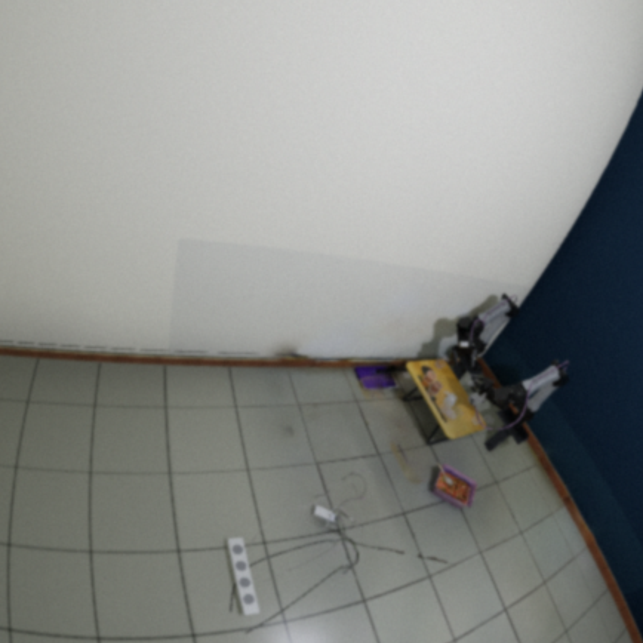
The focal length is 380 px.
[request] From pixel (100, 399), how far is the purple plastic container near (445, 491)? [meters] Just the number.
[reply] 1.54
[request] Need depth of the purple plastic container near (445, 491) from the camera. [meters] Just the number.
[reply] 1.52
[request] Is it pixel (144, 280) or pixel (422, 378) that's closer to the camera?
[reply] pixel (144, 280)
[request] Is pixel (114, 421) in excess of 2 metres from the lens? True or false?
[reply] False.
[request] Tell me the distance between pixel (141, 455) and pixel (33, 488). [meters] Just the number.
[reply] 0.45
